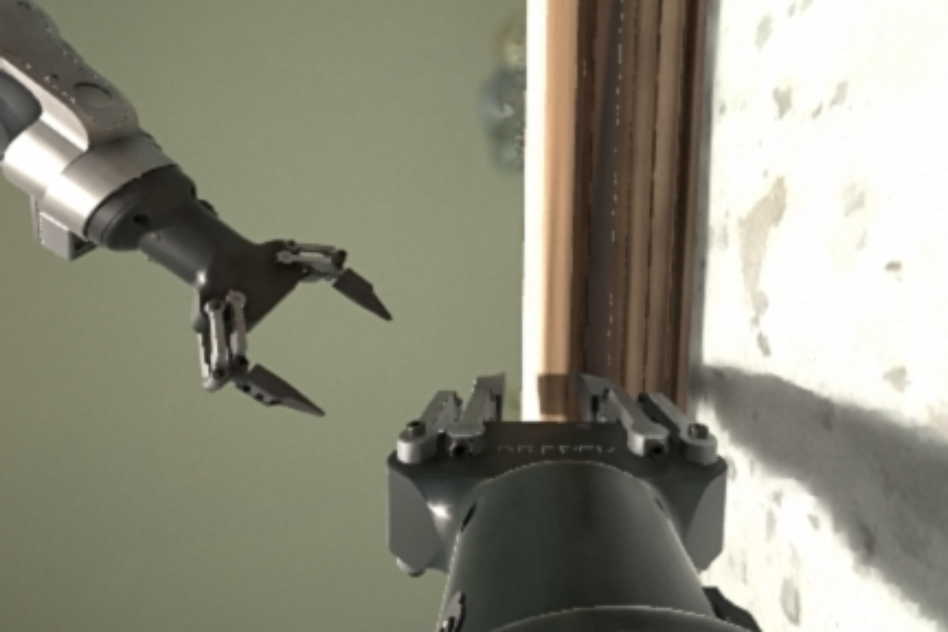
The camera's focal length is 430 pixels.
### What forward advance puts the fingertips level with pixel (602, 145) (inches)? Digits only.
0.6

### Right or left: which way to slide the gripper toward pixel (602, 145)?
right

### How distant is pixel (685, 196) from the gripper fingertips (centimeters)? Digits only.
14.3

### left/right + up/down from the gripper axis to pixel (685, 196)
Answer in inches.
3.7 right / 4.0 up

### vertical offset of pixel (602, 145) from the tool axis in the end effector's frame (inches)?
5.0 up

